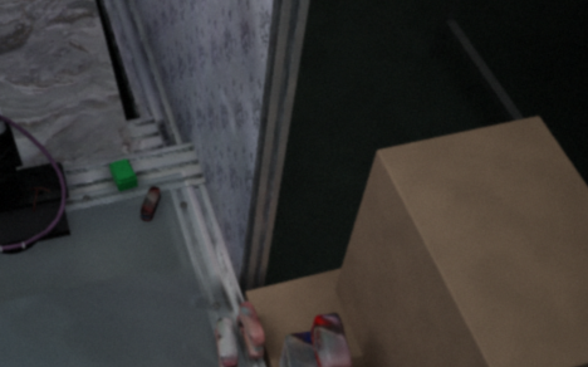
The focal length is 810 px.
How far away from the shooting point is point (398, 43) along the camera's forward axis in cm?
272.6

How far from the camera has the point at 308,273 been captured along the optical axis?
2.144 metres

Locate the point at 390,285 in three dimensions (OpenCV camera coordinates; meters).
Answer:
(0.118, 0.126, 1.004)

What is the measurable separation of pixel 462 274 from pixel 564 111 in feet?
6.232

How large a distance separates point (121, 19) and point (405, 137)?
1125mm

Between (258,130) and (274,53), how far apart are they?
0.392 ft

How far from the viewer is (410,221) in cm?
90.9

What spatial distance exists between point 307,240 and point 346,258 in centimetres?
107.1

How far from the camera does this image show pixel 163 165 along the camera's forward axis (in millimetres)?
1329

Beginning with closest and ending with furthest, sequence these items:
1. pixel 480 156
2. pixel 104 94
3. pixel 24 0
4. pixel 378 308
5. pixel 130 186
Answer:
pixel 480 156 < pixel 378 308 < pixel 130 186 < pixel 104 94 < pixel 24 0

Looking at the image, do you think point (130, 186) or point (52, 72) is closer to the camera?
point (130, 186)

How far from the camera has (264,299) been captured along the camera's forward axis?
3.919ft

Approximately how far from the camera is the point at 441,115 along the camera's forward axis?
2.547 metres

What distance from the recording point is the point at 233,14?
3.121 feet

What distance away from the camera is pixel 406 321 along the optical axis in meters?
0.977

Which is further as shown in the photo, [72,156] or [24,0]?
[24,0]

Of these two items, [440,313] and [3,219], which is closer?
[440,313]

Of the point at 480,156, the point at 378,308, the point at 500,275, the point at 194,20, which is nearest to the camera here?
the point at 500,275

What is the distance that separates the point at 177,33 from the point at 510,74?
1.653m

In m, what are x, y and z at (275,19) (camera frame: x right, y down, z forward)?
(-0.019, -0.171, 0.845)

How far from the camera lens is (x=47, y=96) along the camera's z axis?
54.73 inches

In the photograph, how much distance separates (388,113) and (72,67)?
1290 mm

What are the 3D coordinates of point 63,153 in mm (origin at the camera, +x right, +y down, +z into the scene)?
(-382, -49, 1317)
